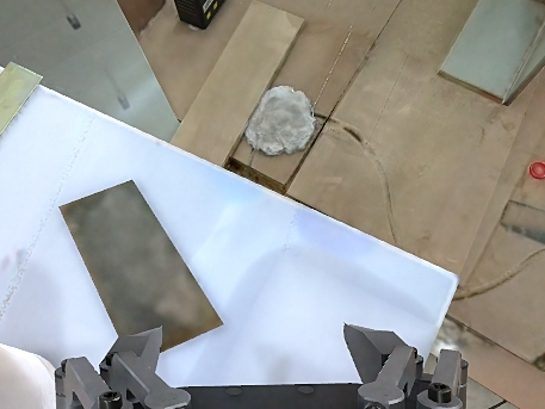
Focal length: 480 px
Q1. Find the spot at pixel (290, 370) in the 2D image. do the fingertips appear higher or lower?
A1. higher

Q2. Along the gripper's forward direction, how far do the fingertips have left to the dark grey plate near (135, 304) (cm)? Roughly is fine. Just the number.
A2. 7

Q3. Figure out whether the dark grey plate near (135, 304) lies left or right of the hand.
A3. left

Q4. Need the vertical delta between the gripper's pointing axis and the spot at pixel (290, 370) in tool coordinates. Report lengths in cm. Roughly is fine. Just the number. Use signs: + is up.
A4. -4

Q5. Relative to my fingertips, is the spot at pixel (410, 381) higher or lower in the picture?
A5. lower

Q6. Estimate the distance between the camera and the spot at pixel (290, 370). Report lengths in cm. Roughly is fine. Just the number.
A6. 28

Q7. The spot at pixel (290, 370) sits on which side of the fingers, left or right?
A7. right

